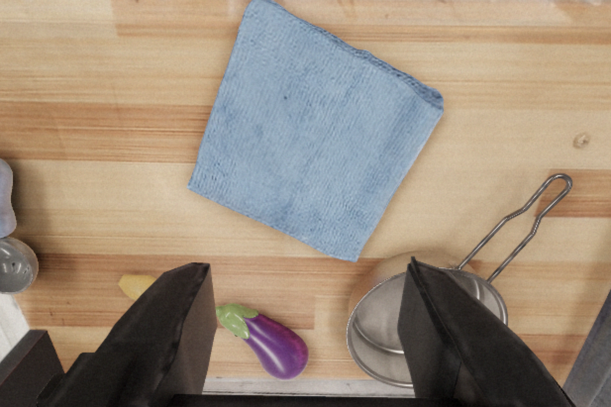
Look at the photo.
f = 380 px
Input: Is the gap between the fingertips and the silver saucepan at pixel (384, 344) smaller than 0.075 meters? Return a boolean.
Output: false
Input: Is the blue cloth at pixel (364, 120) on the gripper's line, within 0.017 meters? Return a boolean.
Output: false
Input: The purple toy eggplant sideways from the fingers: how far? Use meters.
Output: 0.037 meters to the left
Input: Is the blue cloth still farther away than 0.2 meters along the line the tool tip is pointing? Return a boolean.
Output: false
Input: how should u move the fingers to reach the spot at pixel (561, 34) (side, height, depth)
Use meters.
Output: 0.121 meters to the right, 0.068 meters up and 0.115 meters forward
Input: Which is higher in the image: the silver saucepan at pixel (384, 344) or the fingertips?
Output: the fingertips
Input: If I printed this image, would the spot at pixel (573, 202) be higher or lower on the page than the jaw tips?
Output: higher
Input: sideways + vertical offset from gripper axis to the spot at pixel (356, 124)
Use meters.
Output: 0.027 meters to the right and 0.027 meters up
